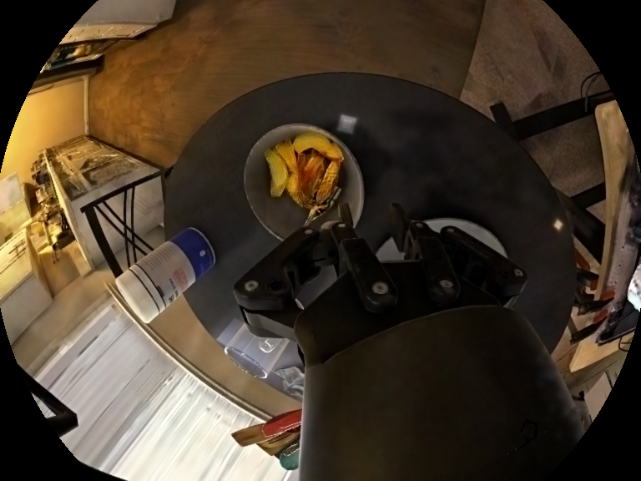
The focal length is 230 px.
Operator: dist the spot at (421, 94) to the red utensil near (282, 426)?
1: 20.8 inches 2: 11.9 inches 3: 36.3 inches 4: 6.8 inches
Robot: 1
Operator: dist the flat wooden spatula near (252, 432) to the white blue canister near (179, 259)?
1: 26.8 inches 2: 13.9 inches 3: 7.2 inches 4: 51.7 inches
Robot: 2
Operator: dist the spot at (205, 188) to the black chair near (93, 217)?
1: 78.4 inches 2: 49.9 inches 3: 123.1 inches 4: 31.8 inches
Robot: 4
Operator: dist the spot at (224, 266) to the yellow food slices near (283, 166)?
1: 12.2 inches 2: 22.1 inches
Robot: 1
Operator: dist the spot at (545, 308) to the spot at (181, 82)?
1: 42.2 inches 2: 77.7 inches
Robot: 2
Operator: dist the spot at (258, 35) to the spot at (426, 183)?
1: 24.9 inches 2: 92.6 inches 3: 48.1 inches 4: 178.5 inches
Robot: 3
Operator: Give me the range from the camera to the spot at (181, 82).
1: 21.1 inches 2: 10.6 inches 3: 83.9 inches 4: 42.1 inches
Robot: 4
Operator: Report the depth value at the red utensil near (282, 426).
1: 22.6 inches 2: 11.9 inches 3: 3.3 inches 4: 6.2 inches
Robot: 2
